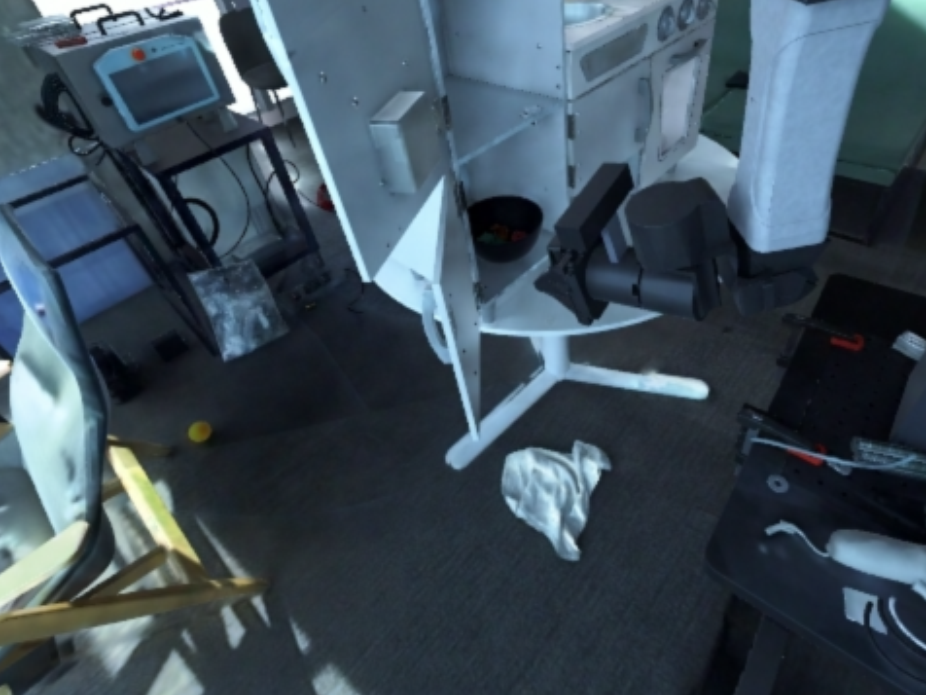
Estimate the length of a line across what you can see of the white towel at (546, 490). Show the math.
Real size ≈ 26.0 cm
Edge pixels: (502, 475), (589, 505)
Size in the image = sqrt((589 - 502)^2 + (505 - 475)^2) = 92 px
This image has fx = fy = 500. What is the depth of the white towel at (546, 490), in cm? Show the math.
Distance = focal length * real size / size in the image = 500 * 26.0 / 92 = 141.3 cm
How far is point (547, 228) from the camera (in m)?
1.03
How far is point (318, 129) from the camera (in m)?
0.43
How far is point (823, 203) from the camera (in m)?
0.37
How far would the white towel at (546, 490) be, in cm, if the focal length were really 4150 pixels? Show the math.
Distance = focal length * real size / size in the image = 4150 * 26.0 / 92 = 1172.8 cm
